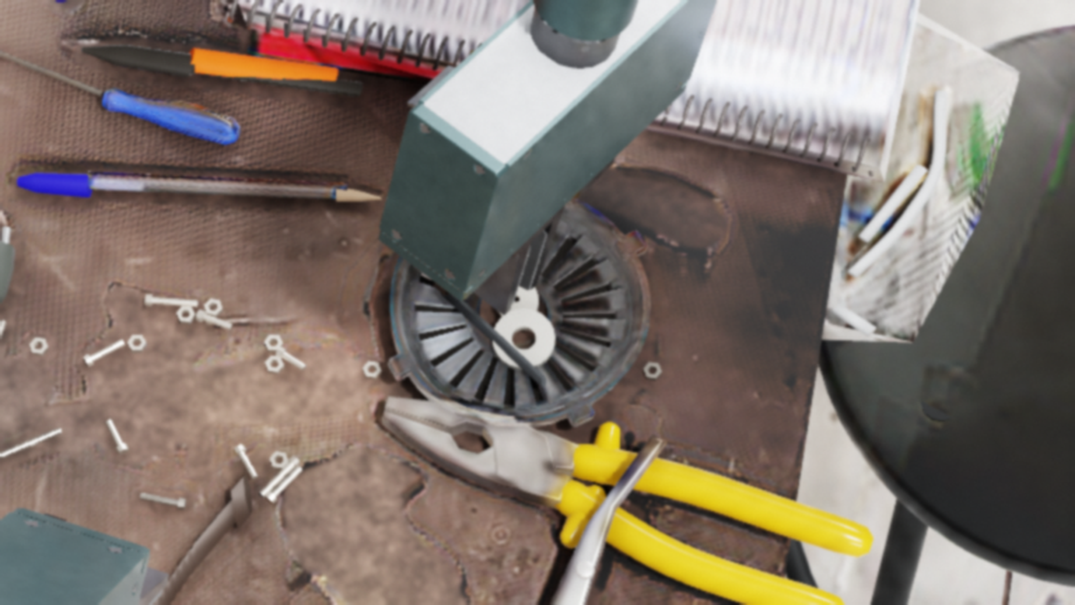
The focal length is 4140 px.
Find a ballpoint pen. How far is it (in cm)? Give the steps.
Position in the image: (244, 188)
Edges: (88, 180), (365, 192)
Size in pixels = √((365 − 88)² + (192 − 180)²) = 277 px
Real size ≈ 11.9 cm
Distance = focal length × real size ÷ size in pixels = 4140 × 11.9 ÷ 277 = 177.9 cm
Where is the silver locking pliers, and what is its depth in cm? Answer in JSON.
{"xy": [584, 555], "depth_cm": 169.0}
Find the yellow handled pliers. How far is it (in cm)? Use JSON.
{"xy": [525, 454], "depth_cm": 172.0}
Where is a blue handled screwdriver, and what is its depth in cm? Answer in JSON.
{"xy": [199, 128], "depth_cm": 178.3}
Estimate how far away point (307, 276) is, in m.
1.766
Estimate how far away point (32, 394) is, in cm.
174.2
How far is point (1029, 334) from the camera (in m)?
2.103
